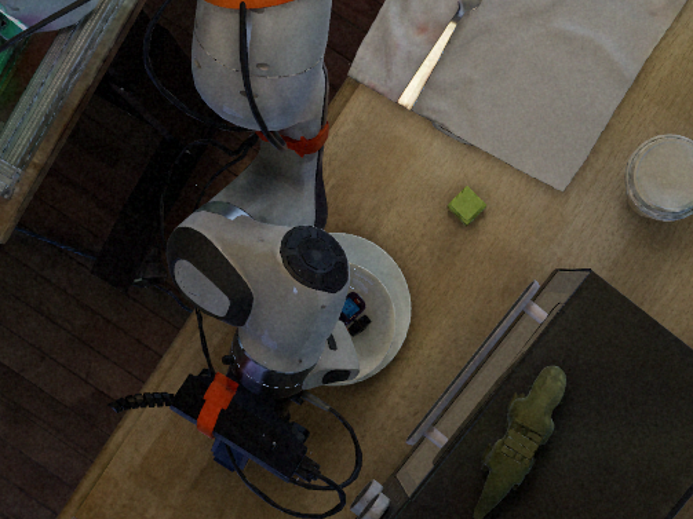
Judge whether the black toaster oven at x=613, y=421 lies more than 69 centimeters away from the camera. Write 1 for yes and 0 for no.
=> 1
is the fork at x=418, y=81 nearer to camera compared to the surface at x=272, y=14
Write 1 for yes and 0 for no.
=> 0
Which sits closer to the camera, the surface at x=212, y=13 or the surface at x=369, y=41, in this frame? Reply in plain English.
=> That's the surface at x=212, y=13.
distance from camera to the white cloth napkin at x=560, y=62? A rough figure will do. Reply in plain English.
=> 159 centimeters.
